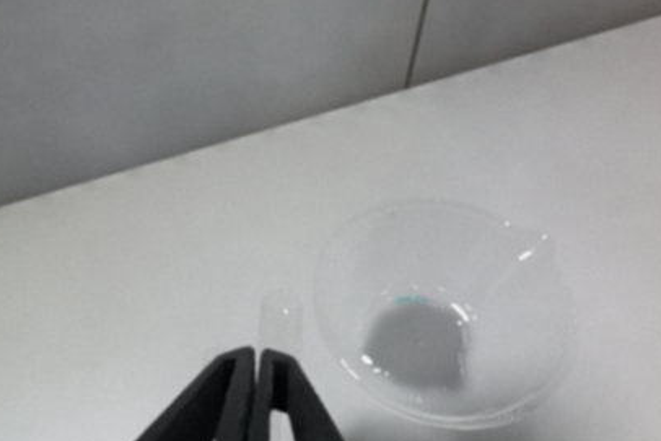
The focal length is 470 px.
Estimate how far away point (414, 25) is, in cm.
26.3
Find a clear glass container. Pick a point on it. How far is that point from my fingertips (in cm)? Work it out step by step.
Where the fingertips would meet: pixel (259, 364), depth ≈ 10.7 cm
Clear glass container: pixel (415, 331), depth ≈ 19.1 cm
Forward = object depth - fingertip depth = 19.1 - 10.7 = 8.4 cm
Right of the fingertips ≈ 5.9 cm
Down from the fingertips ≈ 0.6 cm
Straight-line distance = √(forward² + right² + down²) = √(8.4² + 5.9² + 0.6²) = 10.3 cm
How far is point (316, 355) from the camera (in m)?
0.19
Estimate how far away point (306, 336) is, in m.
0.19
